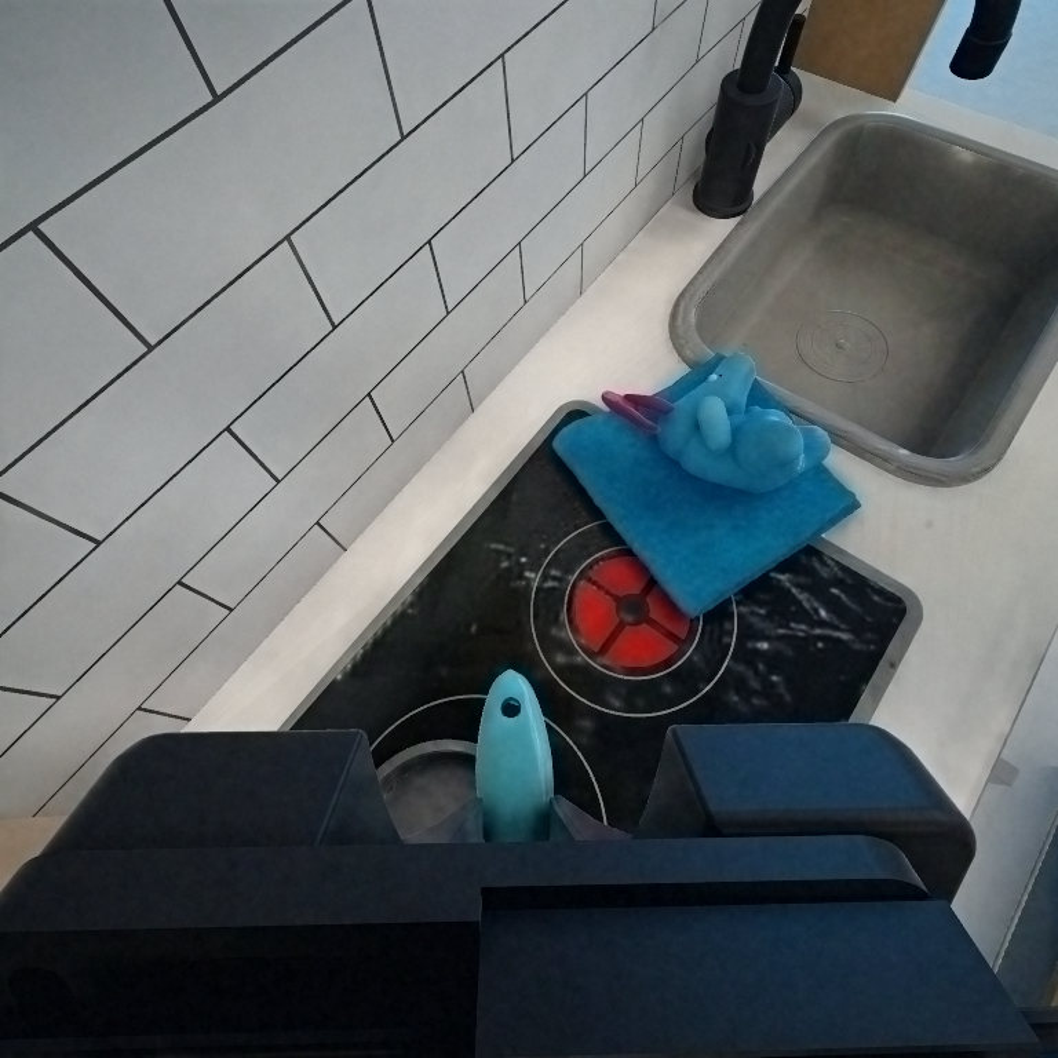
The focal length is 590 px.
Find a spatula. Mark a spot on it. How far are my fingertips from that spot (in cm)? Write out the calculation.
Where the fingertips would meet: at (513, 810), depth ≈ 15.1 cm
Spatula: at (513, 774), depth ≈ 15.1 cm
Forward = object depth - fingertip depth = 15.1 - 15.1 = 0.0 cm
Right of the fingertips ≈ 0.0 cm
Down from the fingertips ≈ -0.9 cm
Straight-line distance = √(forward² + right² + down²) = √(0.0² + 0.0² + (-0.9)²) = 0.9 cm
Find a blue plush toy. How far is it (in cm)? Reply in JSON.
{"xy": [750, 462], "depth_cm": 24.4}
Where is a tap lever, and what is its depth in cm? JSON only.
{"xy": [798, 22], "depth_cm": 30.9}
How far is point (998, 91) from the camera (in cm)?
117.7
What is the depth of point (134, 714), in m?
0.230
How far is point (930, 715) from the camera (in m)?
0.246
